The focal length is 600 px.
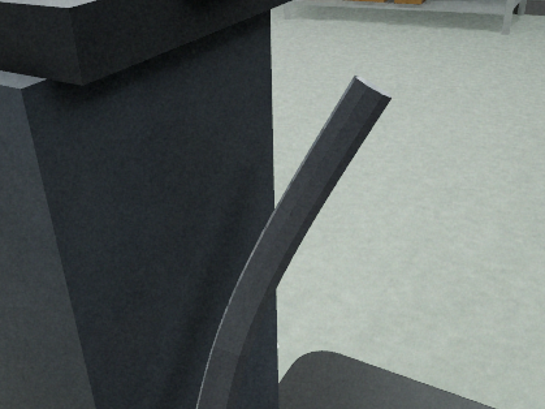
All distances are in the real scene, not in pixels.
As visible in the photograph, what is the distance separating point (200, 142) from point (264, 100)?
5.2 cm

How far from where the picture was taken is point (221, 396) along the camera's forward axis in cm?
22.7

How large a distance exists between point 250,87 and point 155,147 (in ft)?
0.223

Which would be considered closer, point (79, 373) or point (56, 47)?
point (56, 47)

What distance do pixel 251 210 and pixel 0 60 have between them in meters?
0.150

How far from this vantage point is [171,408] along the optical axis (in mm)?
279

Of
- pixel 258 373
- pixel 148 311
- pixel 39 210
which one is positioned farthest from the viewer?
pixel 258 373

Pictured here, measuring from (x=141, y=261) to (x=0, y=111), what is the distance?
8.2 cm

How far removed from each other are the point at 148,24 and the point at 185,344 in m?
0.152

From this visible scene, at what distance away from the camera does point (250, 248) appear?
31.1cm

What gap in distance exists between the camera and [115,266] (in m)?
0.221

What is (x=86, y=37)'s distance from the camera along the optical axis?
0.539 feet

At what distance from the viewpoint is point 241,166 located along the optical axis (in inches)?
11.18

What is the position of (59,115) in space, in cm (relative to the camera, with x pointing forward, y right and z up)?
(18.1, -6.6, 2.7)

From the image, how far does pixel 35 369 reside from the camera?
9.58 inches

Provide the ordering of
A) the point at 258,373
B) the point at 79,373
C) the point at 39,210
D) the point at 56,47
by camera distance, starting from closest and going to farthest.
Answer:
the point at 56,47, the point at 39,210, the point at 79,373, the point at 258,373

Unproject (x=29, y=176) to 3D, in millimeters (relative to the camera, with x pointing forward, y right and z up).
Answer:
(184, -76, 9)

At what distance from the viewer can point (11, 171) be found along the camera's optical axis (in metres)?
0.188

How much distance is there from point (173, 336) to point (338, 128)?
0.400 feet

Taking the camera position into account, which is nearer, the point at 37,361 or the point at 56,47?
the point at 56,47

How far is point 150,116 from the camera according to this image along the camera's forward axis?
21.9cm

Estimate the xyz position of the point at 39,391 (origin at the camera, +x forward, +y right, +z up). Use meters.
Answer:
(0.251, -0.100, -0.080)
